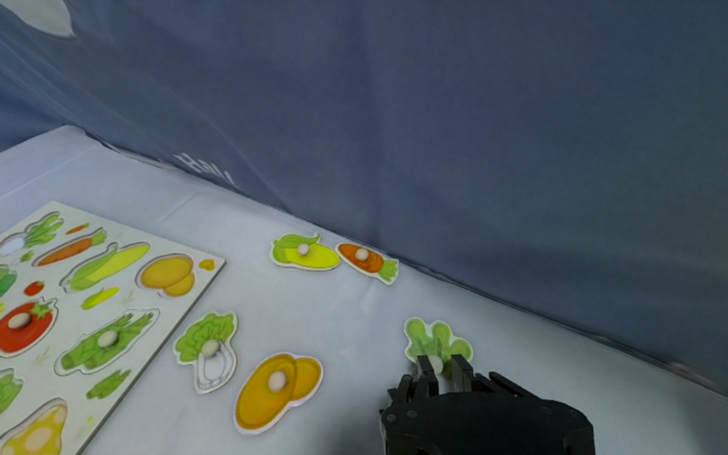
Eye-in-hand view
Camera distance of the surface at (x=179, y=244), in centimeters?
~27.2 centimeters
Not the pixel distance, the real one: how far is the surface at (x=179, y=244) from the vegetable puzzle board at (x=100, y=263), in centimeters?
~8.6 centimeters
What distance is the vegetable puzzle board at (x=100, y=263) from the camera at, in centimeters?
~26.5 centimeters
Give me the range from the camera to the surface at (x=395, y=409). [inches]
~4.4 inches
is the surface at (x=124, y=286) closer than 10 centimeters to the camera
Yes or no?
no
